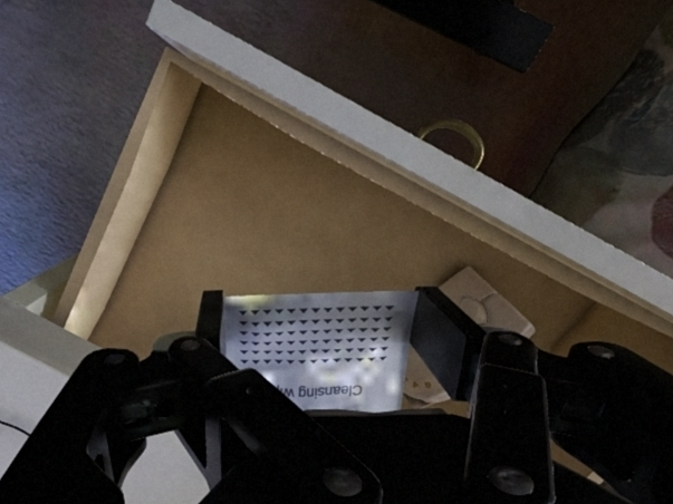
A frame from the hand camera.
Determine whether the spot at pixel (337, 490) is positioned farther from the camera than the spot at pixel (425, 400).
a: Yes
b: No
Answer: b: No
whether the spot at pixel (575, 481) is farther from the viewer than the spot at pixel (144, 186)
a: Yes
b: No
Answer: b: No
Give me the depth of the spot at pixel (115, 284).
a: 76.1 cm
b: 39.5 cm
c: 146.6 cm
Answer: b: 39.5 cm
At what distance from the camera does the spot at pixel (497, 400) appear?
a: 9.9 cm
b: 21.5 cm
Answer: a: 9.9 cm
How long would a straight line from the spot at pixel (425, 400) to the spot at pixel (575, 481) be?
a: 14.4 cm
b: 63.0 cm
c: 30.1 cm
Answer: c: 30.1 cm
How far away does the spot at pixel (348, 445) sit from the point where this was shot?
a: 9.0 cm
b: 18.1 cm
c: 2.2 cm
d: 4.5 cm
Answer: a: 9.0 cm
